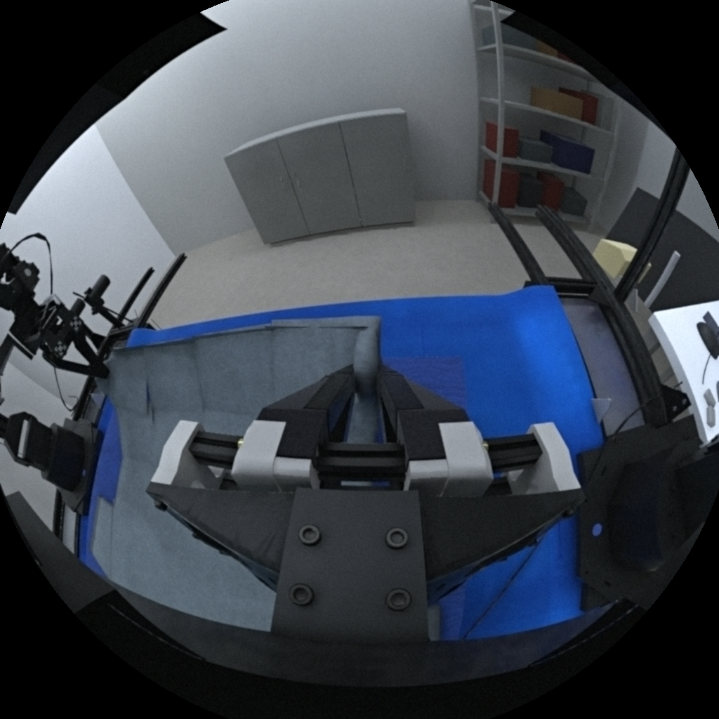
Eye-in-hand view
Query: Point <310, 415> is how far from the camera?
A) 4.2 centimetres
B) 8.5 centimetres
Result: B)
Query: ok so point <137, 329> and point <640, 390>, which one is further away from the camera in this shot
A) point <137, 329>
B) point <640, 390>
Result: A)
Query: Camera distance of point <352, 138>?
A) 67.2 centimetres
B) 37.9 centimetres
C) 119.2 centimetres
D) 21.4 centimetres
Result: C)
Query: Point <411, 185> closer than point <581, 401>?
A) No
B) Yes
Result: A)
Query: Using depth, how far is point <352, 138> from point <411, 185>?
A) 49.9 centimetres
B) 27.7 centimetres
Result: A)
Query: Between point <310, 415> and point <137, 329>, how far is it?
A) 107.2 centimetres
B) 64.1 centimetres
Result: B)
